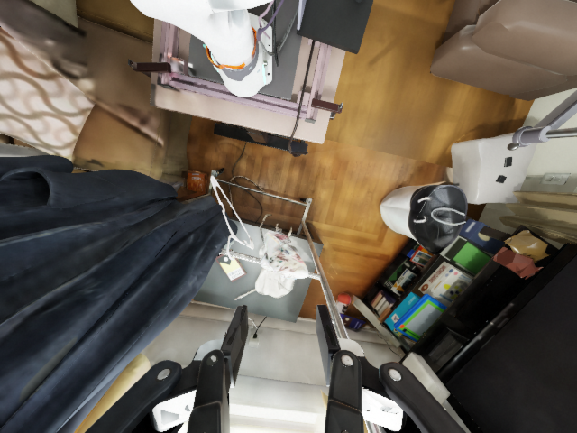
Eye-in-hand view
Between the metal clothes rack at <332, 304> and the laundry basket at <403, 213>, what's the distance?
A) 40.2 inches
B) 183.2 inches
C) 18.8 inches
D) 85.8 inches
Answer:
A
Between pixel <295, 150> and the white hanger at <213, 181>, what's the distance?
A) 29.7 inches
B) 53.2 inches
Answer:
A
Between the white patterned cloth at <274, 255> and pixel <184, 207>, what's the distance?
A) 7.0 inches
B) 15.3 inches
C) 22.6 inches
D) 10.4 inches
Answer:
B
